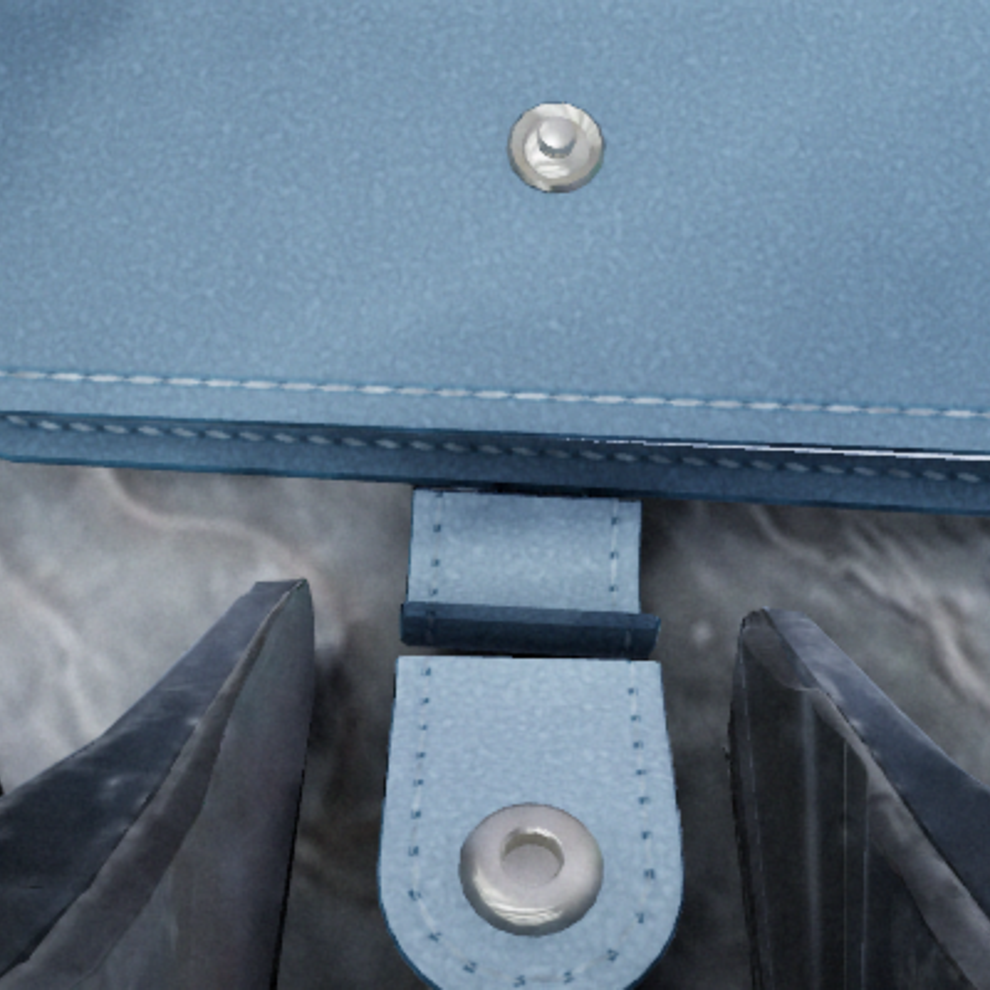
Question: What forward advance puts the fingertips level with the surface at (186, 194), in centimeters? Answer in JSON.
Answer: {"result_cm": 2.7}

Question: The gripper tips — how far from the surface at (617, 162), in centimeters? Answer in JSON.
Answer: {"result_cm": 3.6}

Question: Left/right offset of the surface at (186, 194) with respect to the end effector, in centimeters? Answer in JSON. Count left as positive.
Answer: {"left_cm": 2.9}

